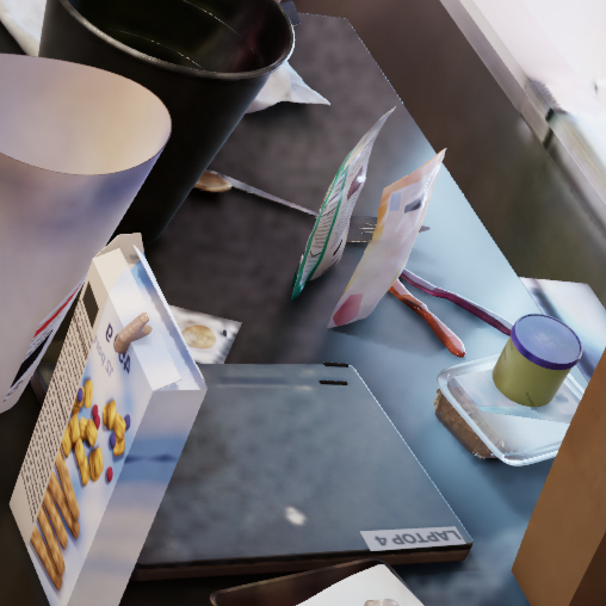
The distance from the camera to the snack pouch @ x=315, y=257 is 3.4 m.
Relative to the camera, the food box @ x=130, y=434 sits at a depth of 2.7 m.
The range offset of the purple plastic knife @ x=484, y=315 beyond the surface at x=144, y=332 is 0.8 m.
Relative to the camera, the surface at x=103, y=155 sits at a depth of 3.0 m.
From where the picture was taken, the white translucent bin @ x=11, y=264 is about 2.9 m away.
